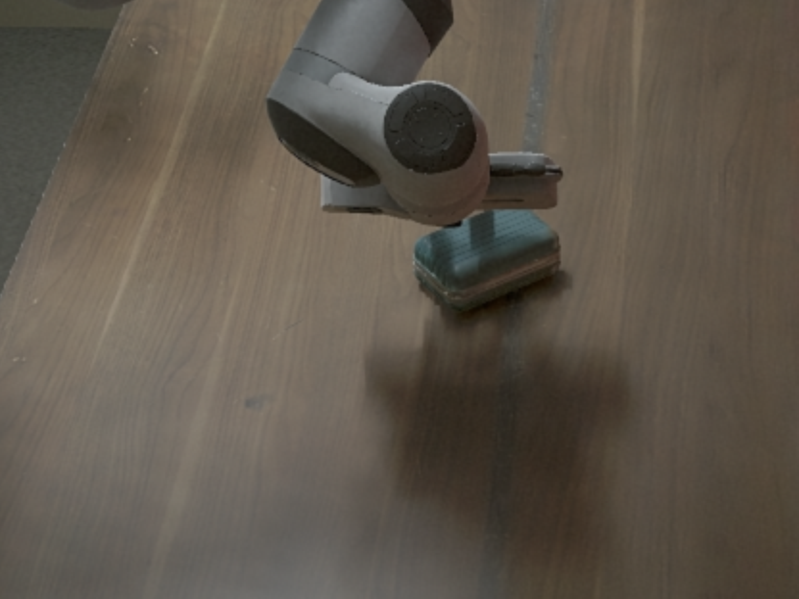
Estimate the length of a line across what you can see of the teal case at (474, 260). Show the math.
Real size ≈ 12.6 cm
Edges: (422, 282), (552, 229)
Size in the image = √((552 - 422)² + (282 - 229)²) = 140 px
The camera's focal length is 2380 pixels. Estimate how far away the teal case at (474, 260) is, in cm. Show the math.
Depth = focal length · real size / size in the image = 2380 · 12.6 / 140 = 214.2 cm
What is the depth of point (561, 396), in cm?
202.1
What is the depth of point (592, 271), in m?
2.162
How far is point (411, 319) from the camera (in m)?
2.121
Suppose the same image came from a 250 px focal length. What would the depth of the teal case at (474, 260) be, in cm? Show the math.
Depth = focal length · real size / size in the image = 250 · 12.6 / 140 = 22.5 cm
